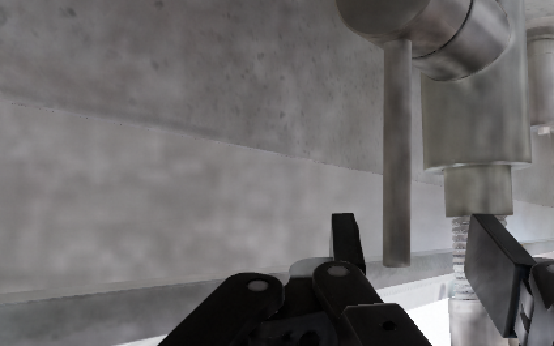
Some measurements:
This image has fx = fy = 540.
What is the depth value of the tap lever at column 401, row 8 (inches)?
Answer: 7.2 inches
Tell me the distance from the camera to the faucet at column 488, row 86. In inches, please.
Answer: 9.0 inches
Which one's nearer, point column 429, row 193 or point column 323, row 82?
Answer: point column 323, row 82
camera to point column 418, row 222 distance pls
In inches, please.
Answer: 14.4 inches
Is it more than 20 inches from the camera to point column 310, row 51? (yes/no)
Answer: no
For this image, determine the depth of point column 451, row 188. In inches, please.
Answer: 9.5 inches
